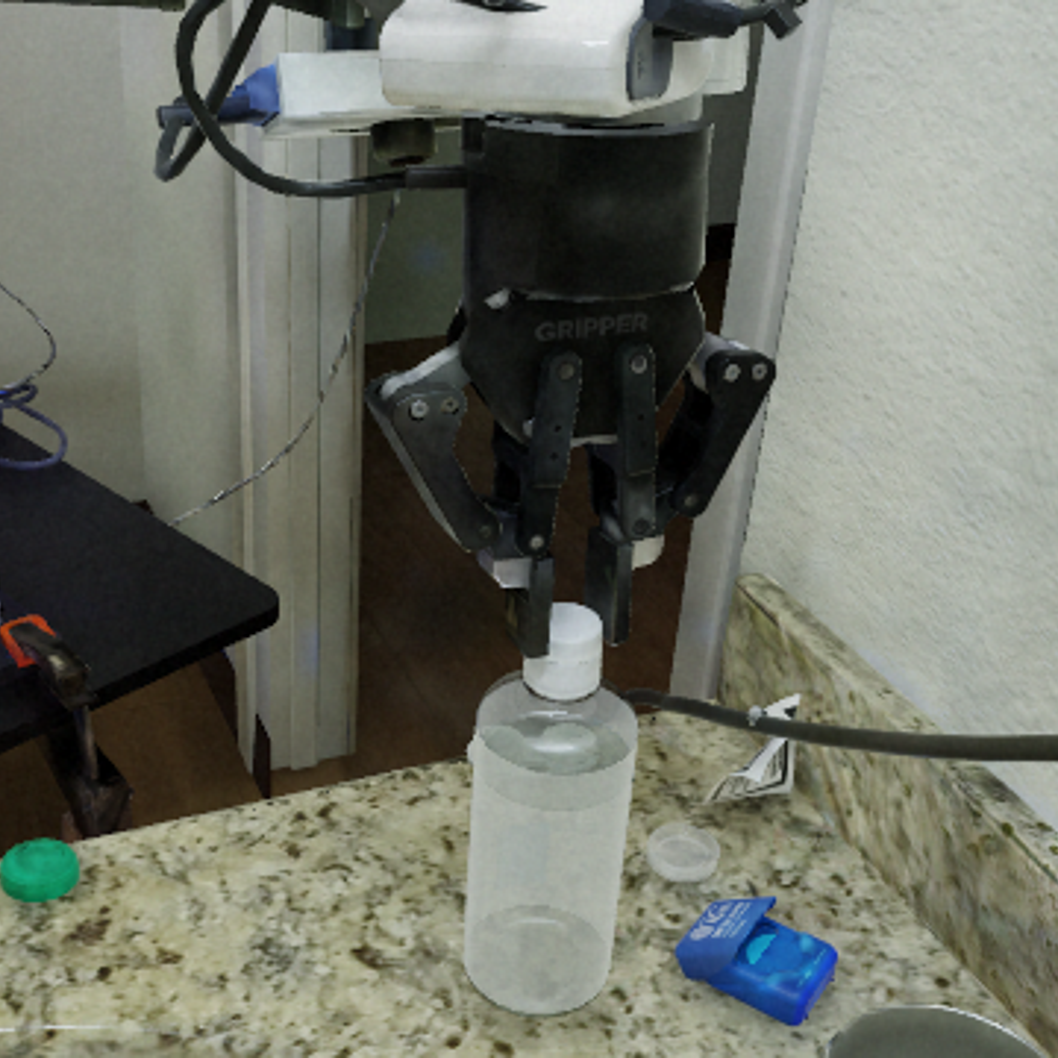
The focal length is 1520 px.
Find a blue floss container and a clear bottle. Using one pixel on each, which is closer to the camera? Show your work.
Blue floss container: pixel (771, 962), depth ≈ 60.8 cm
Clear bottle: pixel (571, 847), depth ≈ 52.7 cm
Depths: 52.7 < 60.8
Closer: clear bottle
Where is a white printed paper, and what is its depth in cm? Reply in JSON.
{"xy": [762, 765], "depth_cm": 63.7}
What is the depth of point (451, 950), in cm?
62.7
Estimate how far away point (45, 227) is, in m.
2.196
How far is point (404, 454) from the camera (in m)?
0.464
